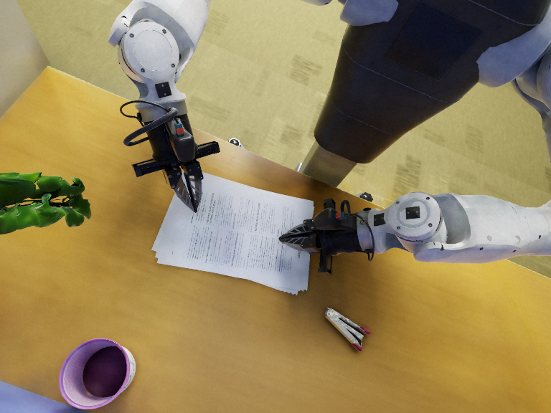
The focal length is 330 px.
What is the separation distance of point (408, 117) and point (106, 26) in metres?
1.924

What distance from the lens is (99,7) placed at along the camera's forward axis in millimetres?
1883

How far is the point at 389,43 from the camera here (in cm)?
45.9

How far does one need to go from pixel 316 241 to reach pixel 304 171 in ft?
0.948

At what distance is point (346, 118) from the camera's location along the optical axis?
616 mm

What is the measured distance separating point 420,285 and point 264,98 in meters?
1.447

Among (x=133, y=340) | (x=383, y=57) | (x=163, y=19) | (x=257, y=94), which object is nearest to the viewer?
(x=383, y=57)

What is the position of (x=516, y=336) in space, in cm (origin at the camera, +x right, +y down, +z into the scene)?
(53.6, 28.9, 74.3)

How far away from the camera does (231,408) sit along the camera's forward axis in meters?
0.562

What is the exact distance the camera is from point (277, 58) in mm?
2048

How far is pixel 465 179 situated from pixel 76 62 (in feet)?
7.395

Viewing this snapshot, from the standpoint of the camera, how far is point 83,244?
612 mm

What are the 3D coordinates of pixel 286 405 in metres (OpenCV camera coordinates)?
(0.020, 0.348, 0.583)

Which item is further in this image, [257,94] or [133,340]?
[257,94]

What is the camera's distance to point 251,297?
0.643 metres

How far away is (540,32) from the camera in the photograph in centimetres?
40.4

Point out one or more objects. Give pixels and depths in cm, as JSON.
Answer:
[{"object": "purple-rimmed container", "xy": [98, 382], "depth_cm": 53.1}]

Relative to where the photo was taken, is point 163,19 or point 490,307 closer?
point 163,19
